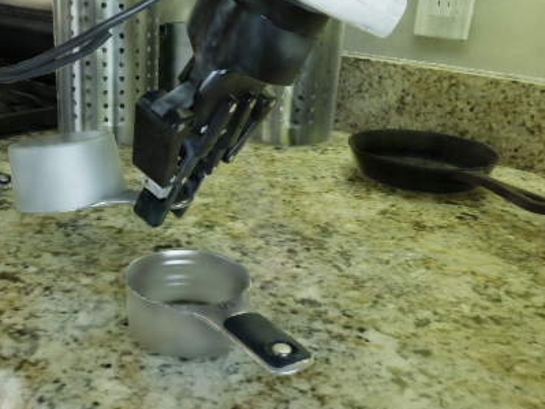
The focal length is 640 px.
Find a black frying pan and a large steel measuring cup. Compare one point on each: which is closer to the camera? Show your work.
Black frying pan: at (399, 166), depth ~ 62.2 cm
Large steel measuring cup: at (73, 179), depth ~ 44.3 cm
Comparison: 44.3 < 62.2
Closer: large steel measuring cup
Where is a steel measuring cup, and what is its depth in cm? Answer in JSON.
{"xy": [165, 309], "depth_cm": 33.4}
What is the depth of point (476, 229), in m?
0.558
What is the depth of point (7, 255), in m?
0.454
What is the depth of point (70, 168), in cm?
44.1
